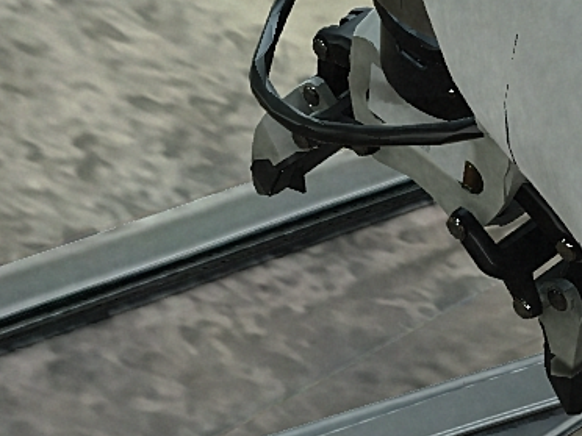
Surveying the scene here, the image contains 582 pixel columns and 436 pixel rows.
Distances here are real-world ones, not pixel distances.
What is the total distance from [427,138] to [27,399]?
0.436 m

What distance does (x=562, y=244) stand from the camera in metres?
0.569

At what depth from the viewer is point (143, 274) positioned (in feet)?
3.102

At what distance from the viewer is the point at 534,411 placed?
2.950 ft

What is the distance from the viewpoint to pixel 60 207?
1005 mm

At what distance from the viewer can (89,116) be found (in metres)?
1.068

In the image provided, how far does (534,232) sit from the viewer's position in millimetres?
590

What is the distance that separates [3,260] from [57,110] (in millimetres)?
132

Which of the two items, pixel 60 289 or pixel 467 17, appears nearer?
pixel 467 17

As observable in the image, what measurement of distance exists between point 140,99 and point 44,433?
10.46 inches

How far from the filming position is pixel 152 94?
1087mm

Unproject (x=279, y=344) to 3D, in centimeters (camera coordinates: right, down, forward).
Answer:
(-0.6, 6.3, 93.5)

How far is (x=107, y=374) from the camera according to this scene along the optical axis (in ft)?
2.992

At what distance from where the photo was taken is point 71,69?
3.611ft

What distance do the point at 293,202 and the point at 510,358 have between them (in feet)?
0.467

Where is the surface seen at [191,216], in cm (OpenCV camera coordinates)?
(-5.1, -0.1, 97.4)

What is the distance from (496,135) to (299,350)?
55.1cm

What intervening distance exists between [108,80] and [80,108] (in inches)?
1.24

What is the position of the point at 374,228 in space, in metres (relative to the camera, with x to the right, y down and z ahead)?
(0.045, 0.006, 1.006)
